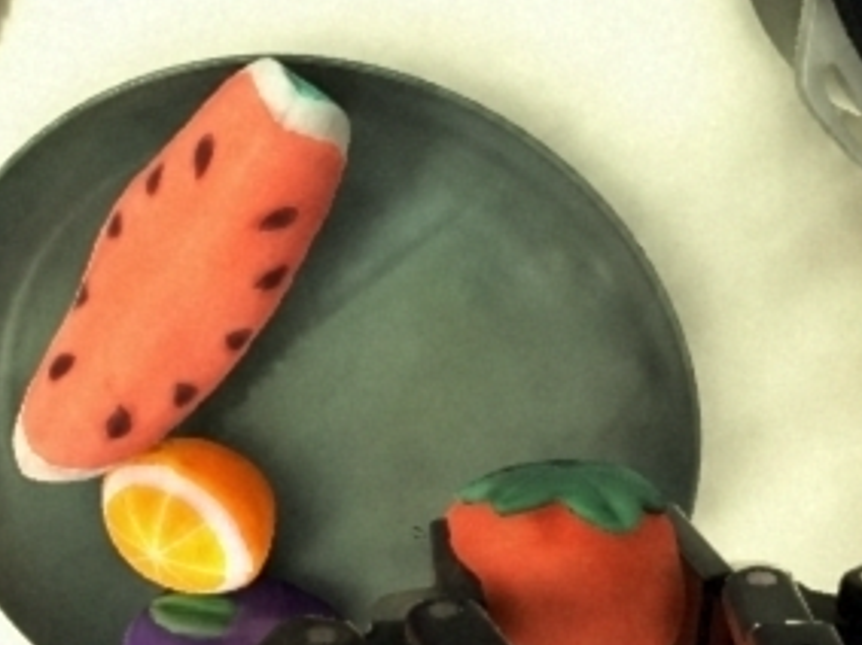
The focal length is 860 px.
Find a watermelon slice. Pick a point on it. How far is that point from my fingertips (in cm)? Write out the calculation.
Where the fingertips would meet: pixel (551, 551), depth ≈ 17.0 cm
Watermelon slice: pixel (226, 196), depth ≈ 19.7 cm
Ahead = object depth − fingertip depth = 19.7 − 17.0 = 2.7 cm
Right of the fingertips ≈ -7.2 cm
Down from the fingertips ≈ -7.7 cm
Straight-line distance = √(ahead² + right² + down²) = √(2.7² + (-7.2)² + (-7.7)²) = 10.9 cm
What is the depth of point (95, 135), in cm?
23.0
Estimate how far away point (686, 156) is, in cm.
24.8
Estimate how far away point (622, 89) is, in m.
0.24
